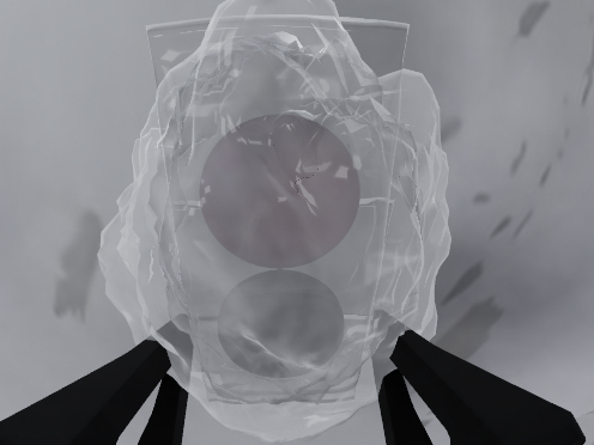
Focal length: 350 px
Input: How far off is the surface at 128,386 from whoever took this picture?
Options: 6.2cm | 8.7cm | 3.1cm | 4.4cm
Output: 6.2cm
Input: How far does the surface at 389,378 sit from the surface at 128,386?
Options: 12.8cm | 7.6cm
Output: 7.6cm
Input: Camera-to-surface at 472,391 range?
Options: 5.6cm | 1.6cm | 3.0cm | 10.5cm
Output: 5.6cm
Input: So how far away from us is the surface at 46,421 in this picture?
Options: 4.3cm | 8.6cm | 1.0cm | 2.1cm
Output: 4.3cm
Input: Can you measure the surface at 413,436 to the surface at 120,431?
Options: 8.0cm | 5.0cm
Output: 8.0cm
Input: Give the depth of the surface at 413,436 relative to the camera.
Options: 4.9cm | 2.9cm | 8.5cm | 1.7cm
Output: 8.5cm
